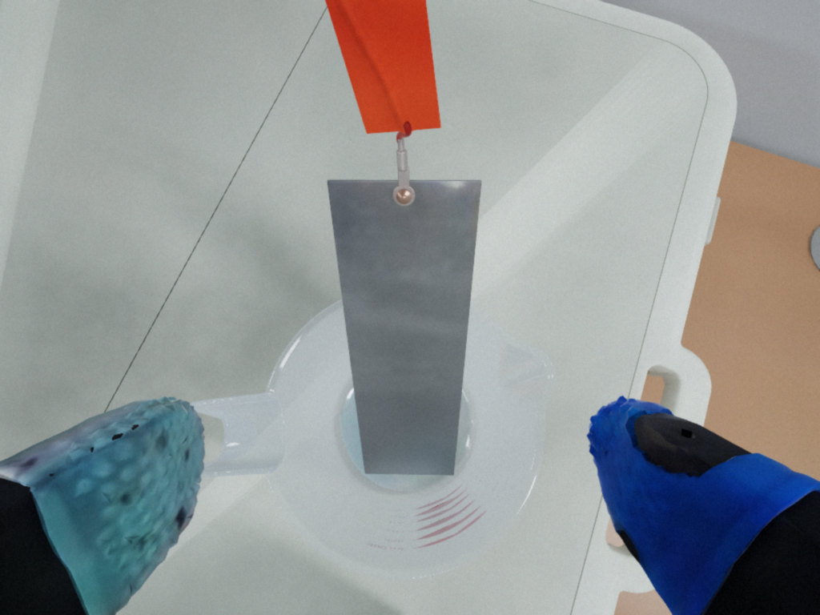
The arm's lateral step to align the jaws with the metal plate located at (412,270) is 0.1in to the right.
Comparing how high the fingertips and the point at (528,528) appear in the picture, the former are higher.
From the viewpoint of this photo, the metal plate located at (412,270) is 5.6in away.
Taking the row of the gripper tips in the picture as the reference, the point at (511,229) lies above it.
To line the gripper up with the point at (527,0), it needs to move 3.2in to the right.
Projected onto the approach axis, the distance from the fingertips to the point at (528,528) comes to 2.4in.
